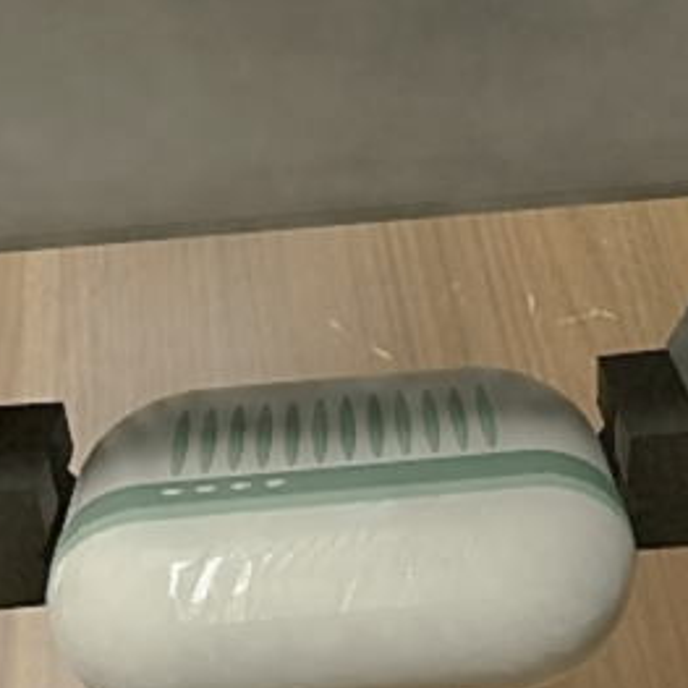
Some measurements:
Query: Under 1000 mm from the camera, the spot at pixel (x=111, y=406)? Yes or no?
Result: yes
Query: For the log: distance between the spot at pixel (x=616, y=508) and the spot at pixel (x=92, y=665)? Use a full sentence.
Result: Measured point to point, the spot at pixel (x=616, y=508) and the spot at pixel (x=92, y=665) are 53 mm apart.
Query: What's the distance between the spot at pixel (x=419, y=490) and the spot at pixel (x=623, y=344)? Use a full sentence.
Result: distance from the spot at pixel (x=419, y=490) to the spot at pixel (x=623, y=344) is roughly 307 mm
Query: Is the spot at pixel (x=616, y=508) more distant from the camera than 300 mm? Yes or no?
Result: no
